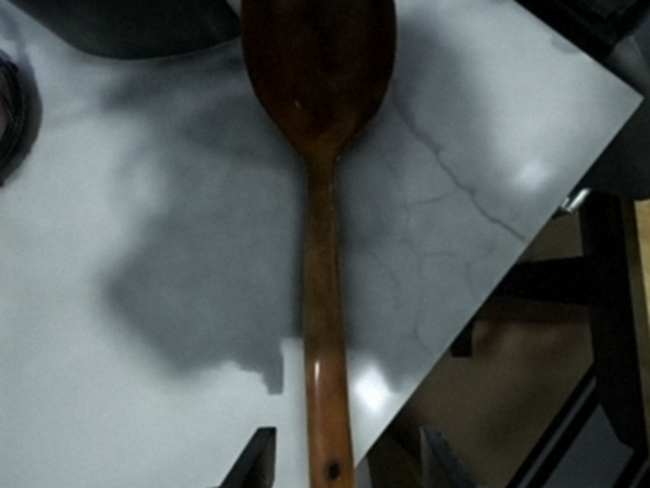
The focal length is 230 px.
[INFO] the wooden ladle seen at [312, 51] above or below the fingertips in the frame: above
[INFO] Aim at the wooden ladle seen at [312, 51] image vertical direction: up
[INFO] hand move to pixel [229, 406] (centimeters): left 7 / up 0 / forward 3
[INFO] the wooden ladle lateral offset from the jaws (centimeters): left 2
